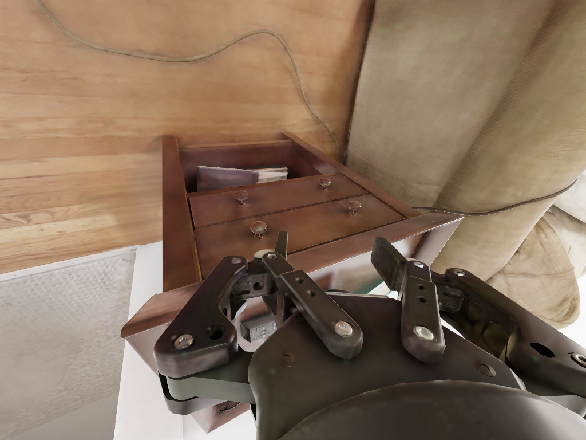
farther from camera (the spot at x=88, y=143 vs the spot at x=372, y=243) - the spot at x=88, y=143
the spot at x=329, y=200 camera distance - 17.1 inches
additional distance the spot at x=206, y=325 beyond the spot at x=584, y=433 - 1.6 inches
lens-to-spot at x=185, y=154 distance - 24.6 inches
